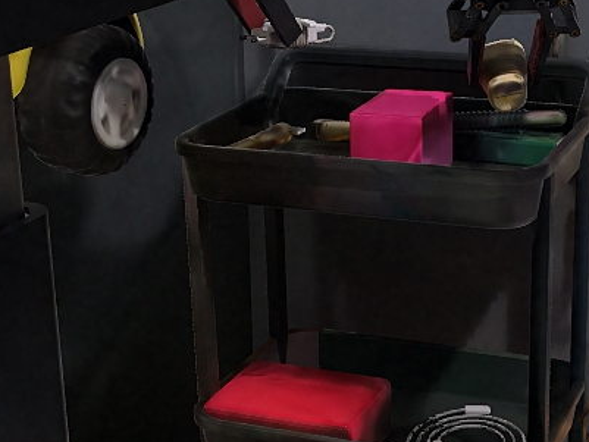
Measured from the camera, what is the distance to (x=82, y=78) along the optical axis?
146.9 centimetres

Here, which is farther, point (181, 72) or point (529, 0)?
point (181, 72)

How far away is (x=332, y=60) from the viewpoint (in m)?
1.56

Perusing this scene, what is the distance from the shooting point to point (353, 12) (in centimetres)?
156.2

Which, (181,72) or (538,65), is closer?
(538,65)

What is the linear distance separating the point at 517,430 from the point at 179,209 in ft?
1.69

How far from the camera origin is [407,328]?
1650 mm

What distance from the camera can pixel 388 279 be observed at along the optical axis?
5.386 ft

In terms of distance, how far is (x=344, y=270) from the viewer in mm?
1662

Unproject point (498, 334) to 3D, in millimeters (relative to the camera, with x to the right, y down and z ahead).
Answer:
(233, 129, 1604)

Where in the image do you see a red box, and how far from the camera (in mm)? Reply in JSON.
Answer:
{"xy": [381, 422], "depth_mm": 1473}

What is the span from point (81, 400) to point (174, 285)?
24.3cm

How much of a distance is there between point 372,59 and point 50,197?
20.14 inches

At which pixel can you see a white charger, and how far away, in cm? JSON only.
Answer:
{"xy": [309, 30], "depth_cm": 141.3}

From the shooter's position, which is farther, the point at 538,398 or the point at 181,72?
the point at 181,72

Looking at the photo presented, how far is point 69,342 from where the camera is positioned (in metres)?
1.89

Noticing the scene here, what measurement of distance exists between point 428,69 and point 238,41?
0.808 feet

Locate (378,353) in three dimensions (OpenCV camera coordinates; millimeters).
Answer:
(96, 152, 1623)

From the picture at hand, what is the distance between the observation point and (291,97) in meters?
1.56

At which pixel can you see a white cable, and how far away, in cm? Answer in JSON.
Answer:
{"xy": [476, 410], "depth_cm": 153.7}
